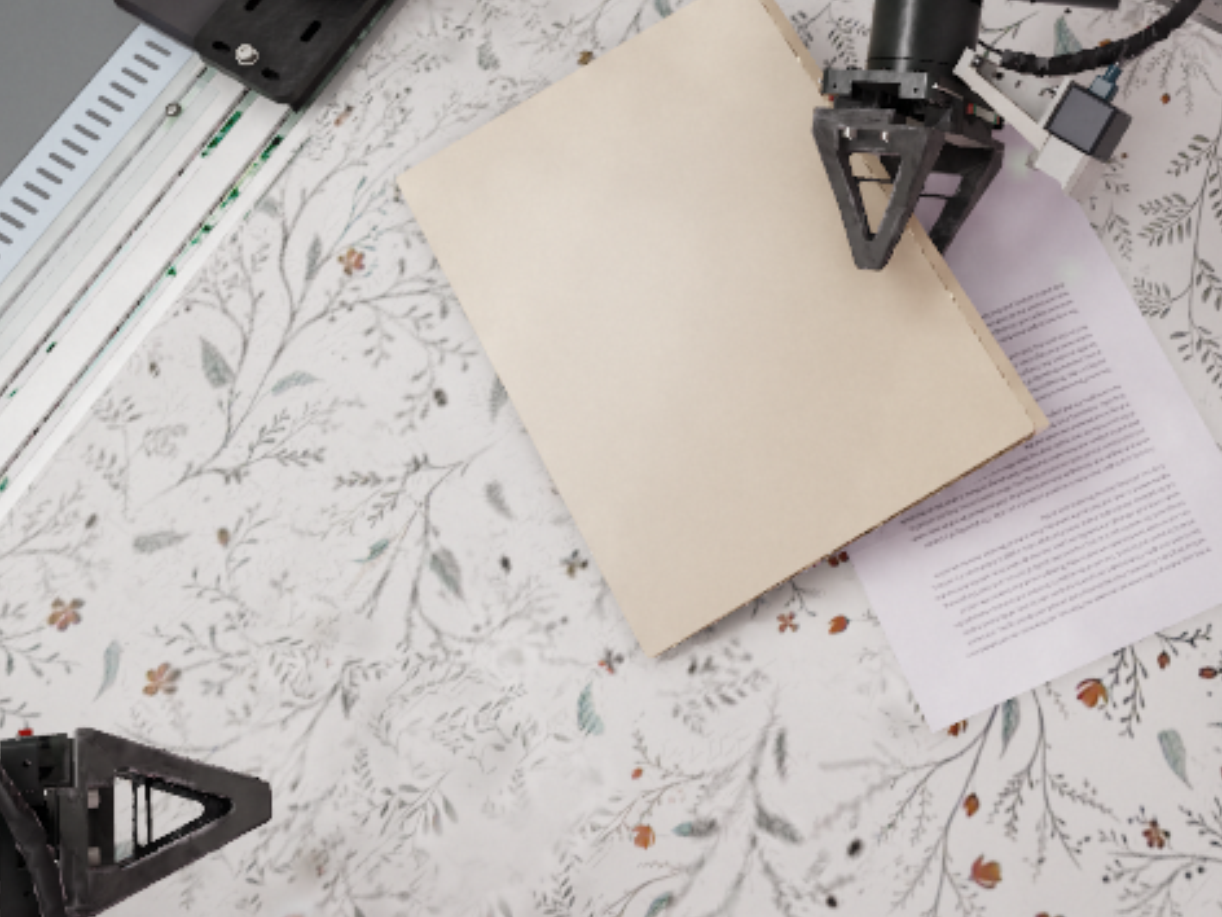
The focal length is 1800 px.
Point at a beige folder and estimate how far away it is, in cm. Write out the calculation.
Location: (850, 405)
Edge pixels: (575, 70), (849, 543)
Apparent span = √((849 - 575)² + (543 - 70)²) = 547 px
Real span ≈ 31.1 cm
Distance = focal length × real span / apparent span = 1800 × 31.1 / 547 = 102.3 cm
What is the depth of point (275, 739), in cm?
90.0
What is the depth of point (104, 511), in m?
0.945
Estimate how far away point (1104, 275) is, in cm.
101.4
